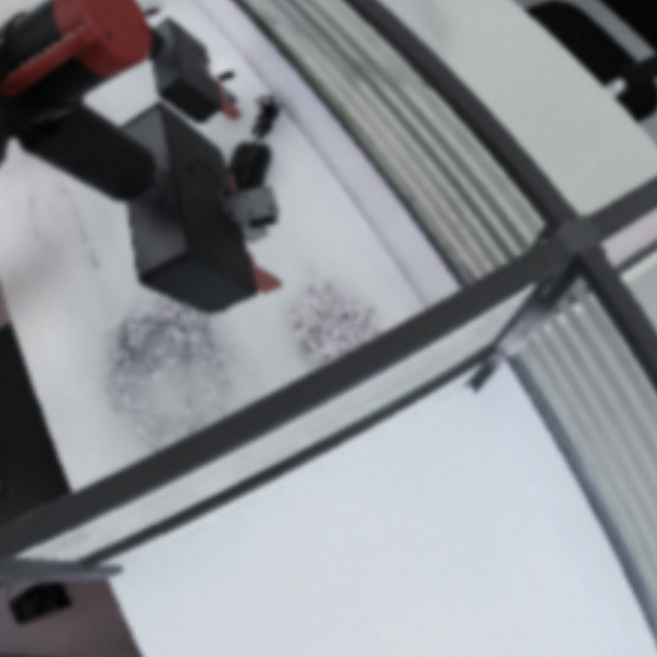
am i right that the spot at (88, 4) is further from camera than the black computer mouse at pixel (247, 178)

no

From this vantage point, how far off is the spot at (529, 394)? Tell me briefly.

Maybe 59.0 centimeters.

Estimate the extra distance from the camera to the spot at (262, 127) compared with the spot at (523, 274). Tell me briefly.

Roughly 46.1 centimeters farther from the camera.

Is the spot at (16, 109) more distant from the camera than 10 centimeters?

yes

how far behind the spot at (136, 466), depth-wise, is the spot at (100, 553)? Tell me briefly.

Approximately 16.7 centimeters.

